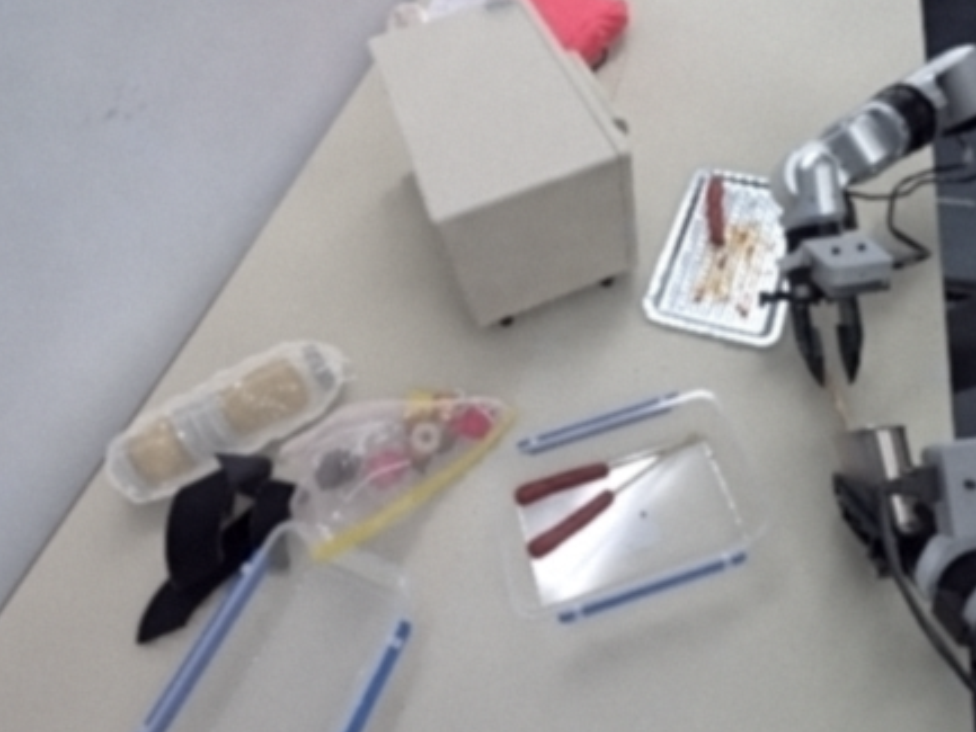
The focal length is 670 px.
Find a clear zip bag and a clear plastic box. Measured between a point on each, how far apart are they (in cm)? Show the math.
Clear zip bag: pixel (404, 449), depth ≈ 55.6 cm
Clear plastic box: pixel (686, 501), depth ≈ 56.7 cm
Offset across the image ≈ 24.0 cm
Depth offset = 56.7 - 55.6 = 1.1 cm
Distance = sqrt(offset across the image^2 + depth offset^2) = sqrt(24.0^2 + 1.1^2) = 24.0 cm
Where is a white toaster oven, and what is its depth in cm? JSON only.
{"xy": [515, 100], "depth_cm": 62.5}
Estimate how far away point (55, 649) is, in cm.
55.5
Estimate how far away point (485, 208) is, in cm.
55.4
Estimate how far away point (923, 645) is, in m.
0.489
